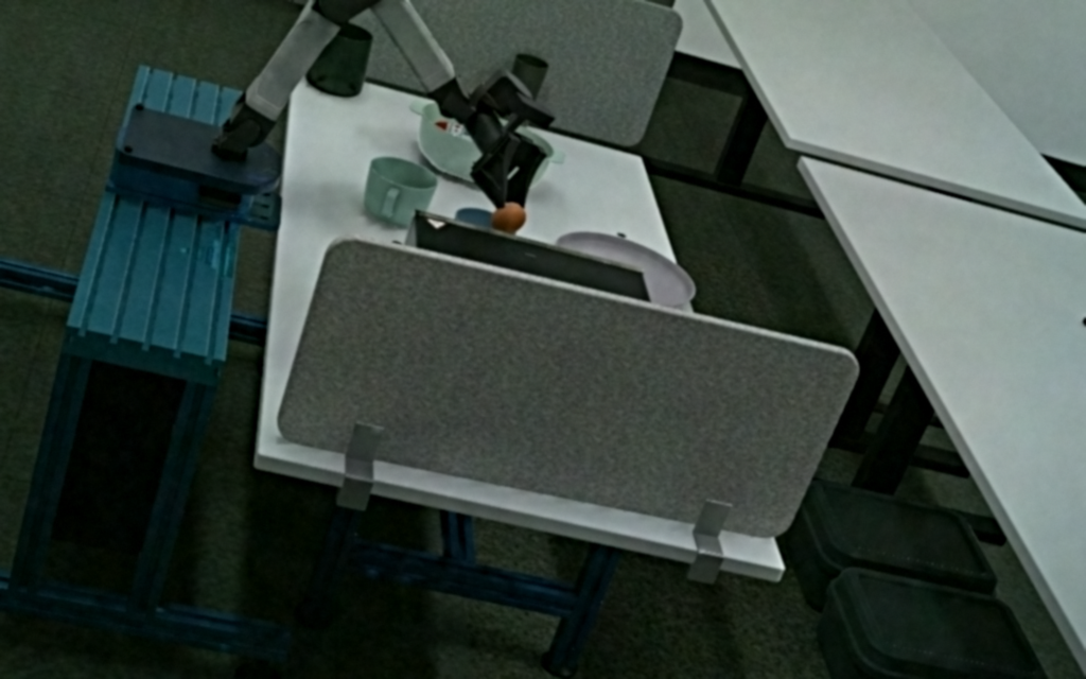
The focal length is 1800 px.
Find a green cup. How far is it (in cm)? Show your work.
Position in the image: (397, 206)
Opposite edges: (365, 181), (430, 202)
Span in the image = sqrt((430 - 365)**2 + (202 - 181)**2) = 68 px
Physical span ~ 12.0 cm
Depth = focal length * physical span / span in the image = 1800 * 12.0 / 68 = 317.6 cm
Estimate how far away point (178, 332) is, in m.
2.625
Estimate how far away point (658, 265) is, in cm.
337.5
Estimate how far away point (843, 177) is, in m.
3.714
